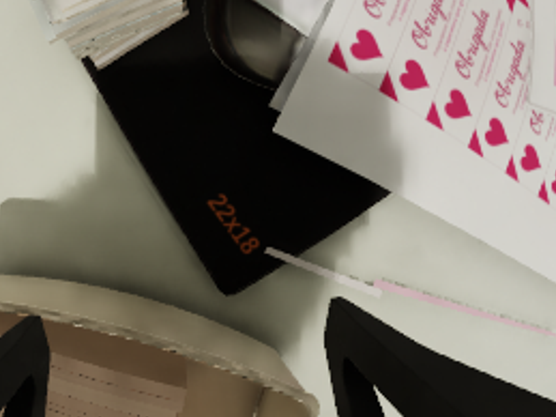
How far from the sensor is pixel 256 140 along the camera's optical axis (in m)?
0.214

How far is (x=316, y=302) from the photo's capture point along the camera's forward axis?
0.743 ft

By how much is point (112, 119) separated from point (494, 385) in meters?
0.186

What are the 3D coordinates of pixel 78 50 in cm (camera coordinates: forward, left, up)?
(17.1, 7.7, 6.2)

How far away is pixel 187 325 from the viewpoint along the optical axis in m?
0.182

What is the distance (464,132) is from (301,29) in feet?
0.281

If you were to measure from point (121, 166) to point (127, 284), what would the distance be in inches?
2.10

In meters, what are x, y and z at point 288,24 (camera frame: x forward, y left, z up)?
(0.186, -0.006, 0.074)

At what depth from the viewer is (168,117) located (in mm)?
205

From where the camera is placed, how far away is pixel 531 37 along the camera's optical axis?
21.0 cm

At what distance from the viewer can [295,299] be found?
0.224 metres

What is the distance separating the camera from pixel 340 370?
0.106 meters

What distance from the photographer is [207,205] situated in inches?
8.29

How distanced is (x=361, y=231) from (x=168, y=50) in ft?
0.401

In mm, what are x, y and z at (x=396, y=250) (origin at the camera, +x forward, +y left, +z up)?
(234, -58, -21)

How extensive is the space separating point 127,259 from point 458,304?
6.65 inches

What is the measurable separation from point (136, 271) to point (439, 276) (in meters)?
0.149

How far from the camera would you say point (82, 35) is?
16.5 centimetres
